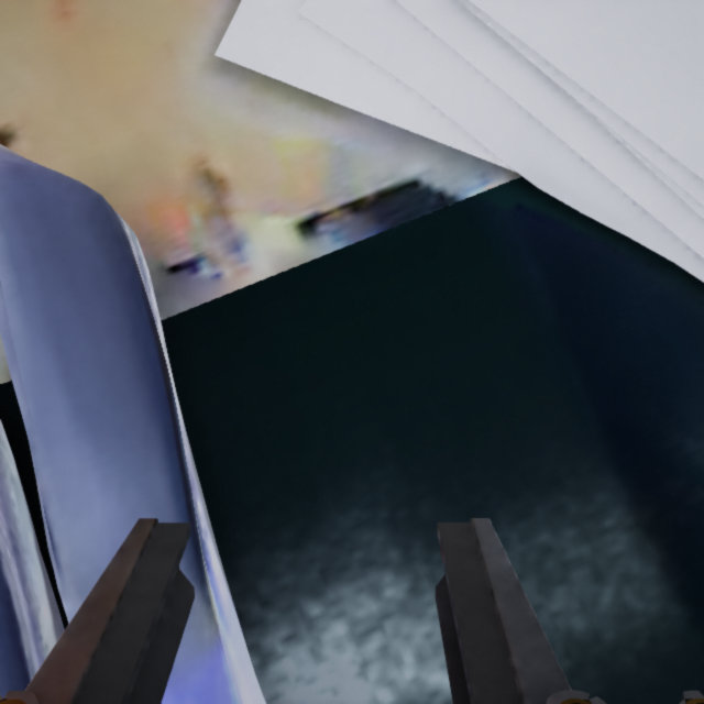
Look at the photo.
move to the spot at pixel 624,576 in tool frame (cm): right by 11, down by 7 and forward by 10
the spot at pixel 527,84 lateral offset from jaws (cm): right by 8
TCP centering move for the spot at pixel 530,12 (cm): right by 8 and up by 14
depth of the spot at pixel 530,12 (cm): 34
